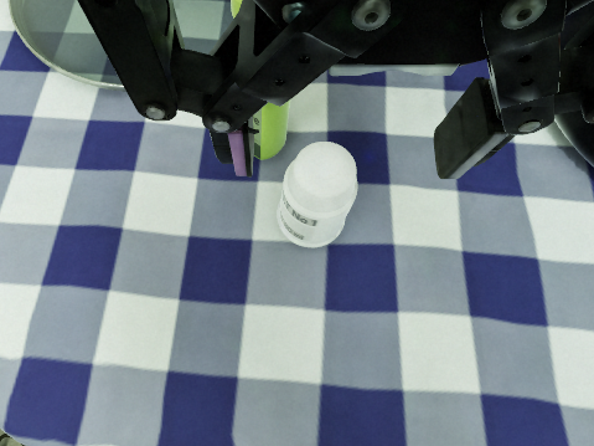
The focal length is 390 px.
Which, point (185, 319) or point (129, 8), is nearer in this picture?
point (129, 8)

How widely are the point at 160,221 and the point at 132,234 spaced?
0.065 ft

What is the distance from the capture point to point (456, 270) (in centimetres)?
25.2

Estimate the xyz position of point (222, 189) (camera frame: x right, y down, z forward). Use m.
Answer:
(-0.052, -0.023, 0.257)

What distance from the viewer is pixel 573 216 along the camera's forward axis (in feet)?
0.89

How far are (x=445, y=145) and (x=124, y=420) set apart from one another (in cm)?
21.3

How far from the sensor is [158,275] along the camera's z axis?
23.5 centimetres

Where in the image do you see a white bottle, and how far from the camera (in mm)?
(316,209), 198 mm

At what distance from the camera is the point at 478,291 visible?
0.25 meters

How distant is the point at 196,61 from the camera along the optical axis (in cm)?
10.7

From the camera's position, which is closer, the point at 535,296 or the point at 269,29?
the point at 269,29

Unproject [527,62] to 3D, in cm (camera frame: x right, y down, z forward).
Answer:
(4.8, -3.4, 8.6)

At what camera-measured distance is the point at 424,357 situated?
0.767ft

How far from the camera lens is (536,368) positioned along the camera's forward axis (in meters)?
0.24

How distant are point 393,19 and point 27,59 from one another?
327 millimetres

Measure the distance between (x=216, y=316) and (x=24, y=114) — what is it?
20.9cm

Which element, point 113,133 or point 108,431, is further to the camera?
point 113,133

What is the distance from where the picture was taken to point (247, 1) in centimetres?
9.9
